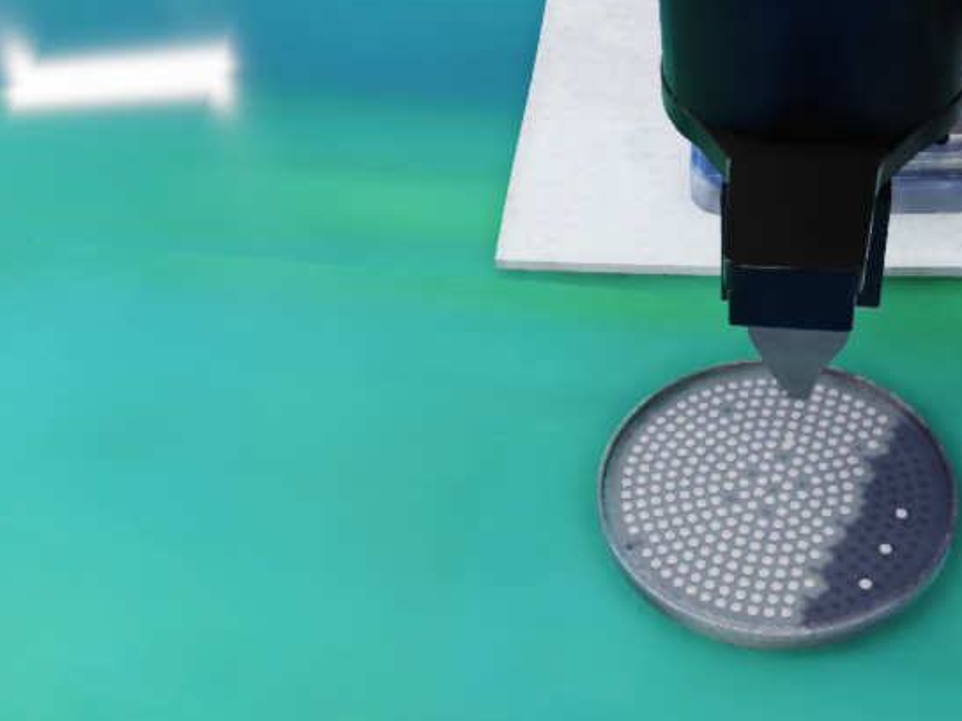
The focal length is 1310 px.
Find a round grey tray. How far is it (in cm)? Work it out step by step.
Location: (764, 561)
Endpoints: (596, 485), (956, 523)
Apparent span = √((956 − 596)² + (523 − 485)²) = 362 px
Actual span ≈ 10.1 cm
Distance = focal length × actual span ÷ apparent span = 1310 × 10.1 ÷ 362 = 36.5 cm
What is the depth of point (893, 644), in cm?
34.4
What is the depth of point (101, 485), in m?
0.410
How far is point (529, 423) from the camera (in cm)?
40.8
